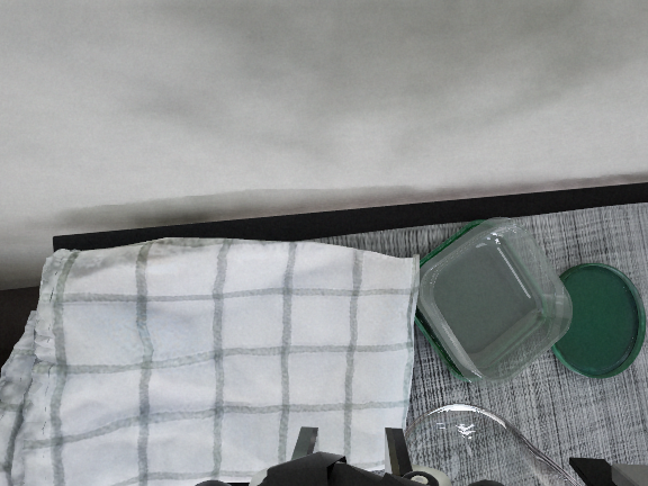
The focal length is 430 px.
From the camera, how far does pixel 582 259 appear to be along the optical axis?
318 millimetres

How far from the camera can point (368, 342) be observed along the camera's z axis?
0.27 m

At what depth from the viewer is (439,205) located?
305 millimetres

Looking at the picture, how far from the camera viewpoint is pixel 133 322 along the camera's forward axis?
237 millimetres

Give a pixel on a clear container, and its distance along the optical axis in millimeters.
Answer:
(510, 289), 298 millimeters

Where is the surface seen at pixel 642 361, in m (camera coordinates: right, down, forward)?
(0.248, 0.092, 0.318)

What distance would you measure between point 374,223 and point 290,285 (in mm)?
76

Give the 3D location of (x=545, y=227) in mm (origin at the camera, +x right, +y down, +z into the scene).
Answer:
(167, -11, 316)

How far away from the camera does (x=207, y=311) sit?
25.2 centimetres

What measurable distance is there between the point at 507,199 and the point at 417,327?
0.12 m

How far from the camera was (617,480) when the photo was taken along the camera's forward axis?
0.07 m

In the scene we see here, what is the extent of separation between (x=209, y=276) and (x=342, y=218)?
99 millimetres

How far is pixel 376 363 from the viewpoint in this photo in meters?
0.27

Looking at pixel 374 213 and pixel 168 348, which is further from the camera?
pixel 374 213

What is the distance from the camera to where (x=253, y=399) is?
26.2 cm

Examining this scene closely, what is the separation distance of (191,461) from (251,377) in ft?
0.18

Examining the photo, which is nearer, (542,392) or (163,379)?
(163,379)
